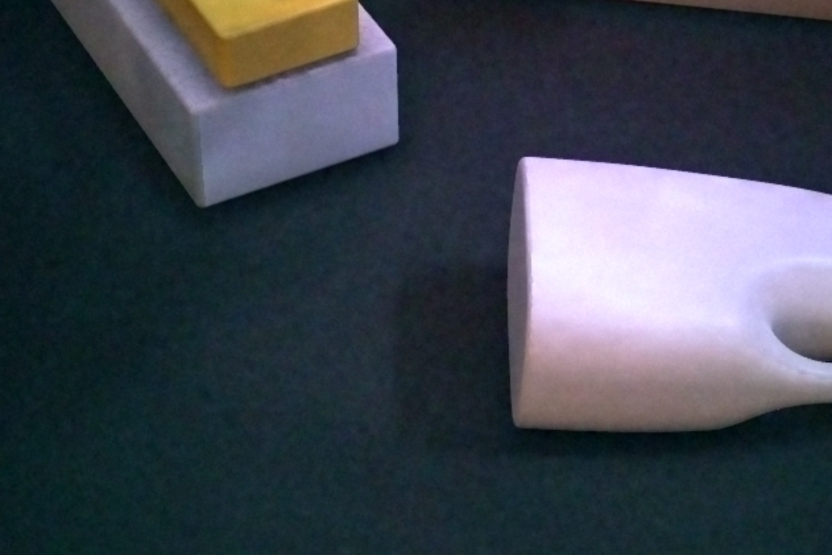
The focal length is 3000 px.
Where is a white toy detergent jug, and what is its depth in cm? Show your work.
Position in the image: (769, 297)
Edges: (723, 428), (738, 179)
Apparent size = sqrt((738 - 723)^2 + (428 - 179)^2) = 249 px
True size: about 3.9 cm
Depth = focal length * true size / apparent size = 3000 * 3.9 / 249 = 47.0 cm
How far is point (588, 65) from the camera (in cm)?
52.0
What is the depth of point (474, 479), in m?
0.443
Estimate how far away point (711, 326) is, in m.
0.434
